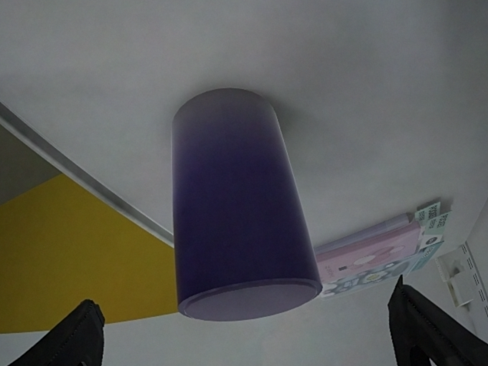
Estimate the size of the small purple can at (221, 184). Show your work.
True size: about 9.4 cm
Edges: (199, 94), (255, 318)
Size in the image = sqrt((255 - 199)^2 + (318 - 94)^2) = 231 px
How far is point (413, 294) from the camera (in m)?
0.086
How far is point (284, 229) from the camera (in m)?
0.109
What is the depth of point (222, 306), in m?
0.111
